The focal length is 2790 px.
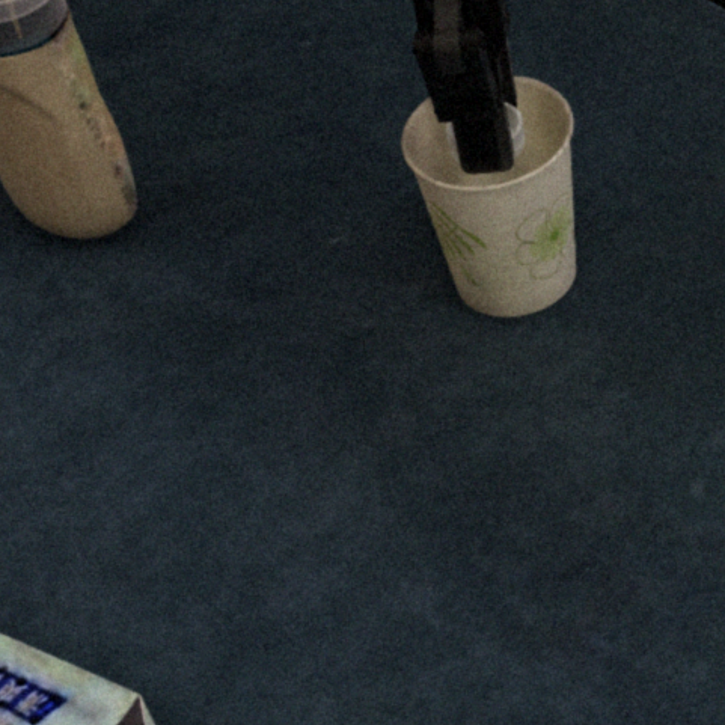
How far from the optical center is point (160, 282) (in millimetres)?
1279

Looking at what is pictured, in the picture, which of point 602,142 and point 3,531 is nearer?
point 3,531

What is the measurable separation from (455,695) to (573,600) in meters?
0.063

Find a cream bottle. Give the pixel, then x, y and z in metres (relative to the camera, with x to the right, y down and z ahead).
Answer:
(65, 186), at (-0.136, -0.080, 1.280)

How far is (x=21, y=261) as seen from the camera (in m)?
1.309

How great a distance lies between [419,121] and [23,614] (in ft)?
0.883

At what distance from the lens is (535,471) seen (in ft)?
3.766

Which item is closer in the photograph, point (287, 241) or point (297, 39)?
point (287, 241)

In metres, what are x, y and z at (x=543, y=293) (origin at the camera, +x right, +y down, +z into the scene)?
(0.078, -0.030, 1.210)

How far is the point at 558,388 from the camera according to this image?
3.873 feet

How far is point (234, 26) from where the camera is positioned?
55.58 inches

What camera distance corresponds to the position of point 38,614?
114.3 cm

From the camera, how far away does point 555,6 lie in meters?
1.373

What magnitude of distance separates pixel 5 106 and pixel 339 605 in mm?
299

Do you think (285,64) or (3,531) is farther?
(285,64)

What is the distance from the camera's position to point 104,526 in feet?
3.845

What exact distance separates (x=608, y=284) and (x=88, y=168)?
243 millimetres

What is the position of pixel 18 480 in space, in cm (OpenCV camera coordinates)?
(-14.8, 5.1, 120.2)
